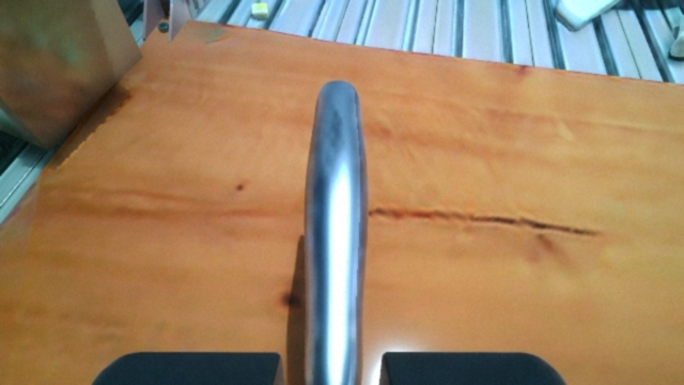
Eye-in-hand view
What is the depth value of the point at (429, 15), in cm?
40 cm
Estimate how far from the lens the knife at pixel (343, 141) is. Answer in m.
0.14 m
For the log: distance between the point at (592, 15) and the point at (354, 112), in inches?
14 in
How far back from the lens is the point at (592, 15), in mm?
390 mm
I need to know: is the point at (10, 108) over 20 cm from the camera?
Yes
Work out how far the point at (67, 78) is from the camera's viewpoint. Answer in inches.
12 in
